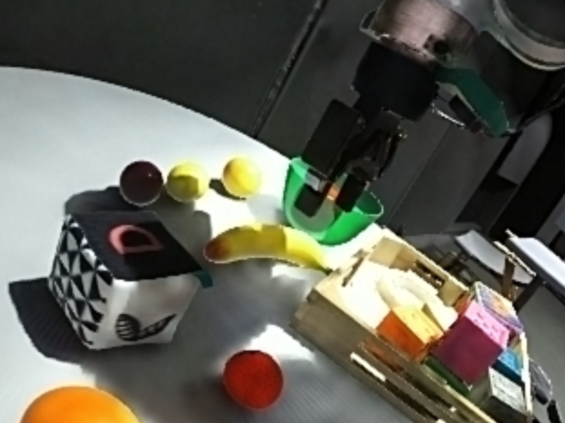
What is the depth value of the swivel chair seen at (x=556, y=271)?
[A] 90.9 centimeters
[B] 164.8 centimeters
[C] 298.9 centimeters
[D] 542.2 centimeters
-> [B]
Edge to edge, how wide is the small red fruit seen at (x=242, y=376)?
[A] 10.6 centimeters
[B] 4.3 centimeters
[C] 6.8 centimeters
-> [B]
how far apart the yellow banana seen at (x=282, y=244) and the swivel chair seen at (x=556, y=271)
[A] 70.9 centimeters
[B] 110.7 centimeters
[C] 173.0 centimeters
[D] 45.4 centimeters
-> [C]
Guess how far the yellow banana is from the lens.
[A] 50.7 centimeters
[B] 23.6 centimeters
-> [A]
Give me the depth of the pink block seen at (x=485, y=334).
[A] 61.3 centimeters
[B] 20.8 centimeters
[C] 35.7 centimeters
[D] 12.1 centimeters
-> [C]
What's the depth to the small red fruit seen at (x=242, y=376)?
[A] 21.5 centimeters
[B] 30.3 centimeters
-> [B]
